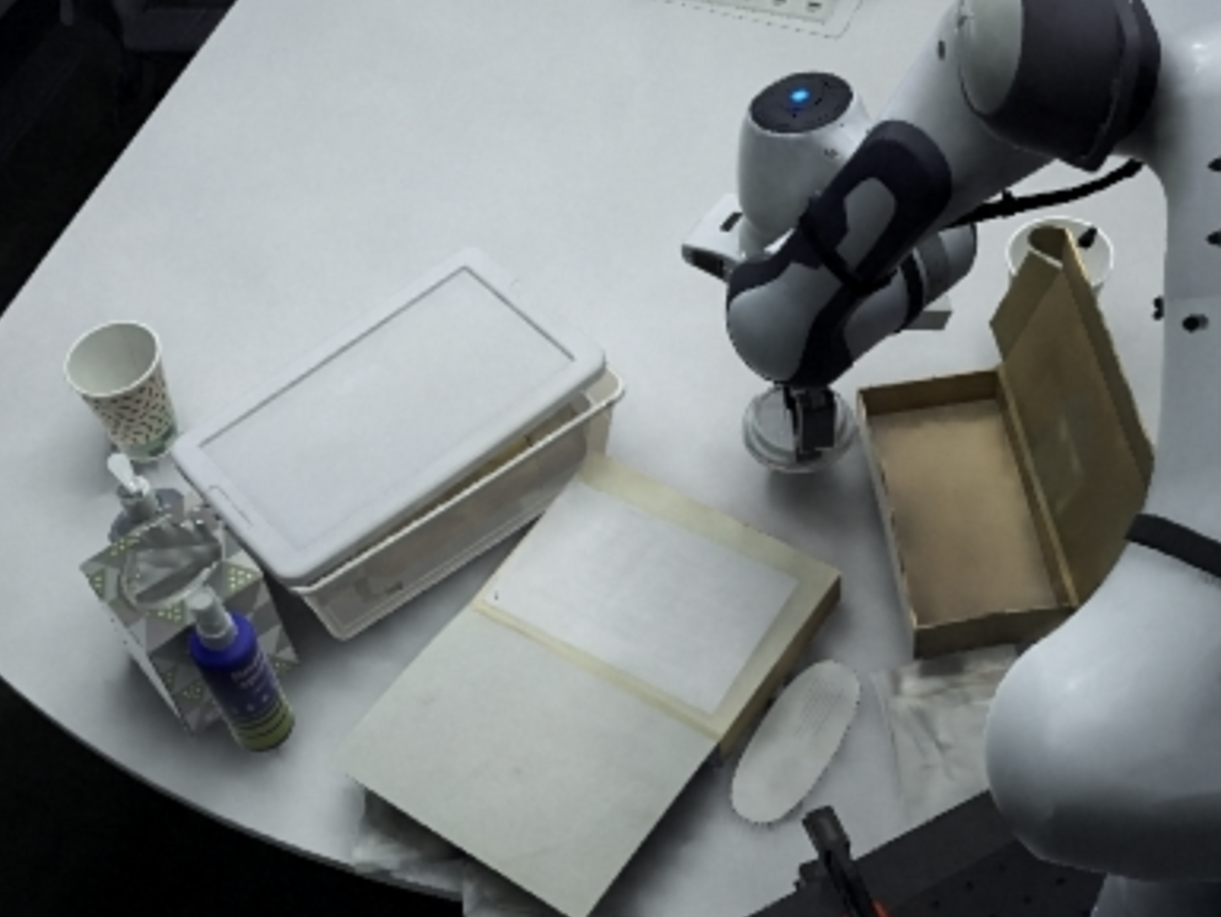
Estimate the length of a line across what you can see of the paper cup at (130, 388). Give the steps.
Physical size ≈ 7.7 cm
Edges: (95, 416), (161, 365)
Apparent size = √((161 - 95)² + (416 - 365)²) = 83 px
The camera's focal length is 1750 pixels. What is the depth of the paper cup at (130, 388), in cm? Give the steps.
Depth = focal length × physical size / apparent size = 1750 × 7.7 / 83 = 162.3 cm
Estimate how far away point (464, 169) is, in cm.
179.4
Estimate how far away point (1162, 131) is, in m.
0.74
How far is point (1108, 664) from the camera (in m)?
0.72
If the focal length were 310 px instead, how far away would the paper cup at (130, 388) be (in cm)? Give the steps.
Depth = focal length × physical size / apparent size = 310 × 7.7 / 83 = 28.8 cm
